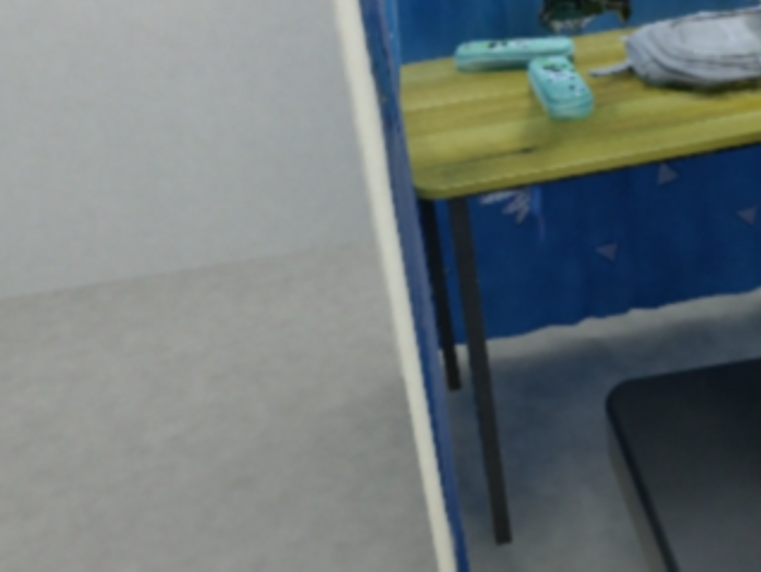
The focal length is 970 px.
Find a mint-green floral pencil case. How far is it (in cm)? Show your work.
Location: (563, 96)
Opposite edges: (538, 99), (581, 77)
Size in pixels = sqrt((581 - 538)^2 + (99 - 77)^2) = 48 px
Actual size: about 7.8 cm
Distance = focal length * actual size / size in pixels = 970 * 7.8 / 48 = 157.6 cm
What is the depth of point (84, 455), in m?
2.112
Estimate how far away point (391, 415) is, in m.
2.120
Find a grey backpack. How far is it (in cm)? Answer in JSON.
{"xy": [704, 44], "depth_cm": 168.9}
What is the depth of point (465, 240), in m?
1.465
